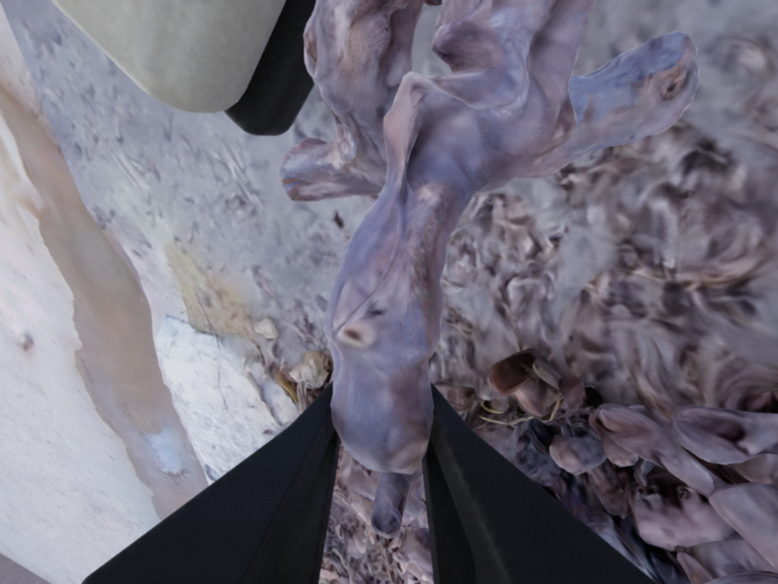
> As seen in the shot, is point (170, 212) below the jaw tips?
no
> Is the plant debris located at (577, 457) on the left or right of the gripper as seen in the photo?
right
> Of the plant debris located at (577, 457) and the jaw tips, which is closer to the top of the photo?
the jaw tips
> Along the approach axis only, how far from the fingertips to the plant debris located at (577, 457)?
about 14.4 cm
